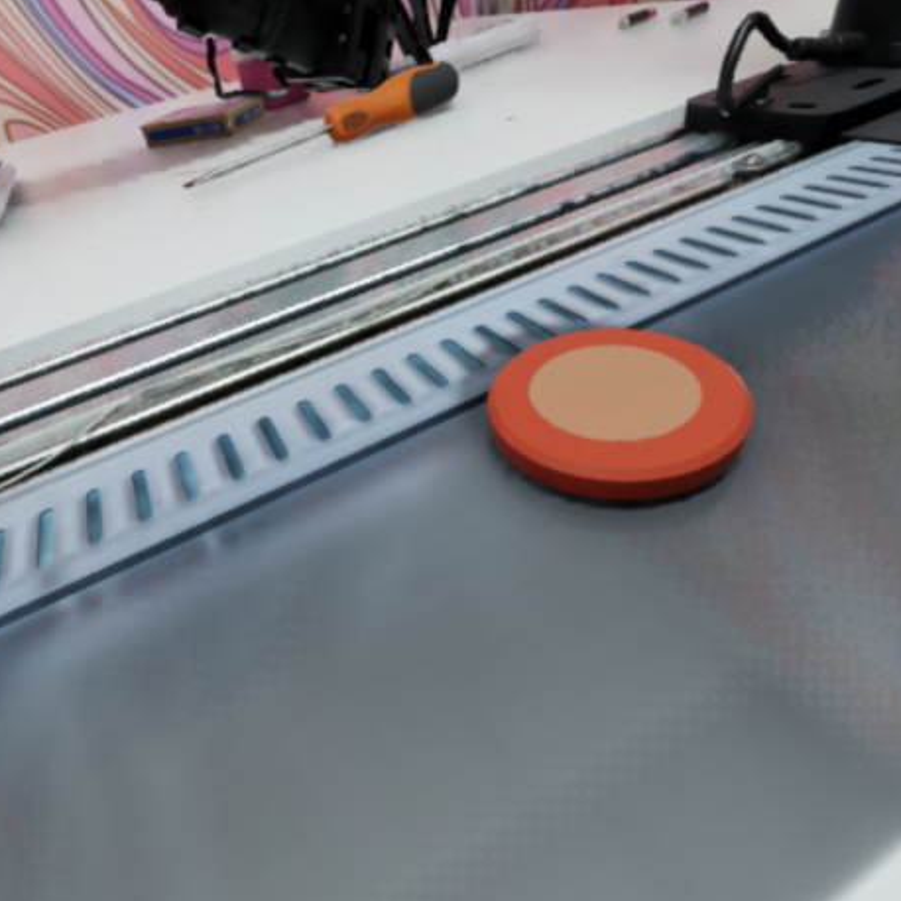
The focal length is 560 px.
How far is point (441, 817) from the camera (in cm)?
7.3
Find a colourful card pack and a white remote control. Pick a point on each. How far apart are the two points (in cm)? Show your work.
Colourful card pack: pixel (252, 113), depth: about 47.0 cm
White remote control: pixel (467, 50), depth: about 47.8 cm
Offset in the image plane: about 19.1 cm
Depth offset = 47.8 - 47.0 = 0.8 cm
Total distance = sqrt(offset in the image plane^2 + depth offset^2) = sqrt(19.1^2 + 0.8^2) = 19.1 cm
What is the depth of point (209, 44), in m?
0.370
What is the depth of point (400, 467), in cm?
12.5
